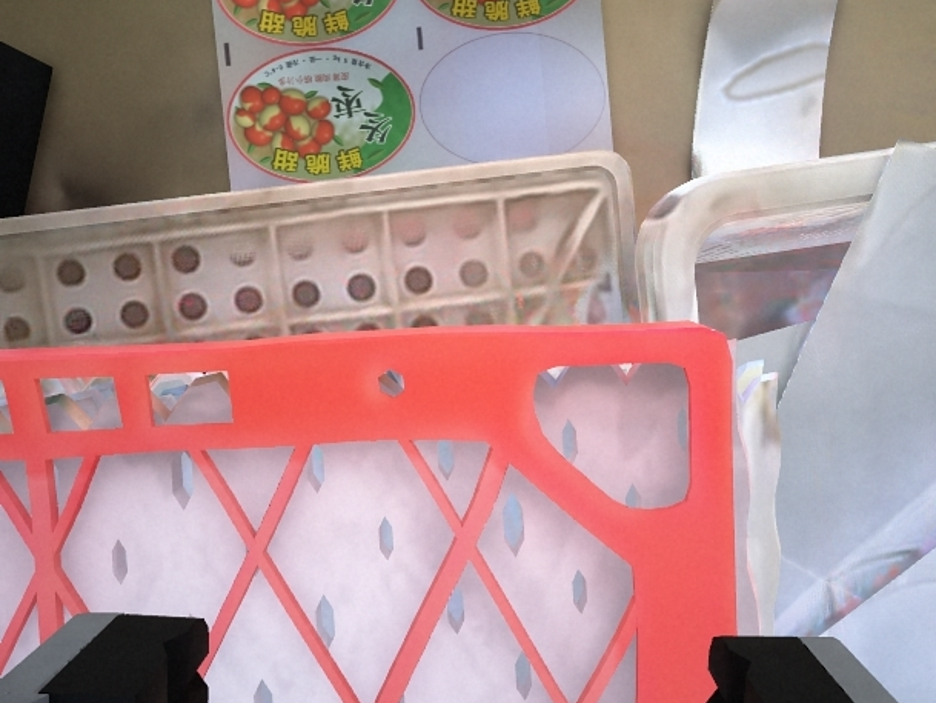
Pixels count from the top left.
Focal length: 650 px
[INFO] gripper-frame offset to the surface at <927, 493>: 21.2 cm right; 5.7 cm down; 21.8 cm forward.
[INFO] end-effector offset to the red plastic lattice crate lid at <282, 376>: 3.9 cm left; 2.9 cm up; 5.5 cm forward.
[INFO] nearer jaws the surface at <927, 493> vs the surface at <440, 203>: The surface at <440, 203>.
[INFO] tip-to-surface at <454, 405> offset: 0.3 cm left; 2.2 cm up; 5.6 cm forward.
